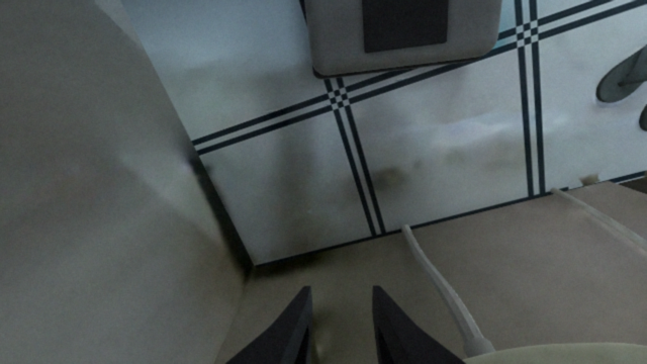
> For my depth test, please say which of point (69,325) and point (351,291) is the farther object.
Point (351,291)
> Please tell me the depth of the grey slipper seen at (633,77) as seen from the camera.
Roughly 771mm
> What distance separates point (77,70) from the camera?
Roughly 606mm
